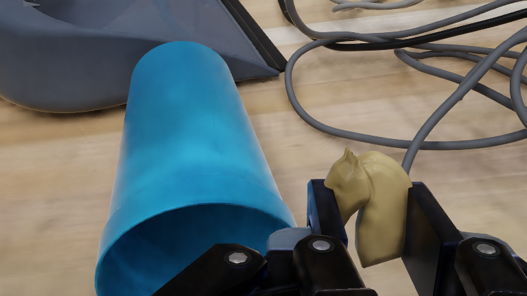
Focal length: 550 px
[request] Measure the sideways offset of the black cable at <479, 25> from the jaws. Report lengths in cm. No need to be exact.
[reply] right: 10
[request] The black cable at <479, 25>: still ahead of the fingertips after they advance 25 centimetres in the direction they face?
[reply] No
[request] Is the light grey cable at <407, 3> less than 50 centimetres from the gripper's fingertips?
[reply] Yes
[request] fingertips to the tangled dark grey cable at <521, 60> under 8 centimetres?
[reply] No
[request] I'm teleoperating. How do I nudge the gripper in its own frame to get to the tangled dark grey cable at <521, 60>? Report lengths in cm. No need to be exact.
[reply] right: 10 / up: 2 / forward: 13
